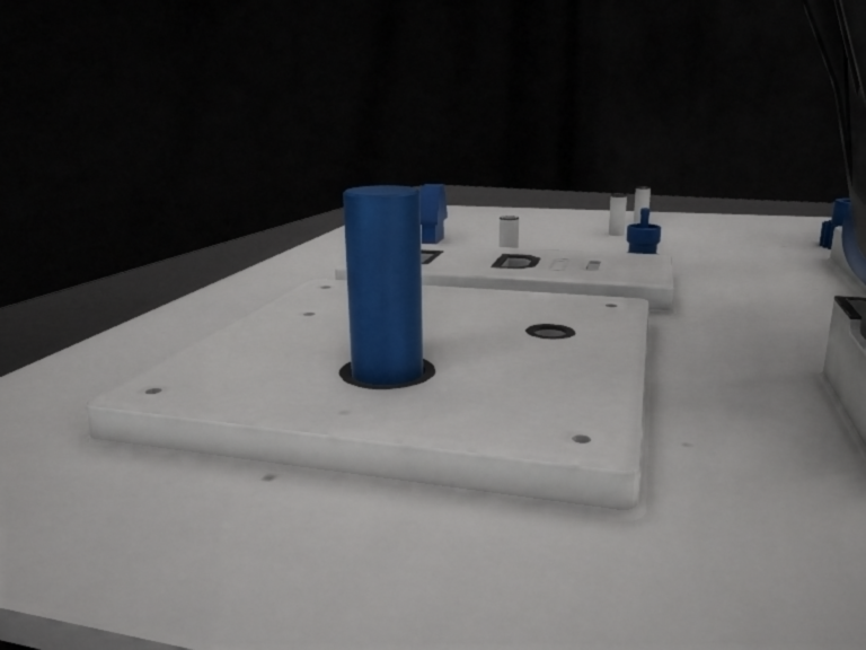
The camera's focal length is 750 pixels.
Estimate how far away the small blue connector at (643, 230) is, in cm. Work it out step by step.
Real size: about 1.3 cm
Endpoints: (626, 230), (660, 230)
Size in the image = 660 - 626 = 34 px
Distance = focal length * real size / size in the image = 750 * 1.3 / 34 = 28.7 cm
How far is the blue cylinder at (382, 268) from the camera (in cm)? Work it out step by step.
Real size: about 4.2 cm
Endpoints: (381, 185), (385, 384)
Size in the image = sqrt((385 - 381)^2 + (384 - 185)^2) = 199 px
Distance = focal length * real size / size in the image = 750 * 4.2 / 199 = 15.8 cm
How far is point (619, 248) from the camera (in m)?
0.337
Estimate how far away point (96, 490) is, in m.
0.138
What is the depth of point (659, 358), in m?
0.201
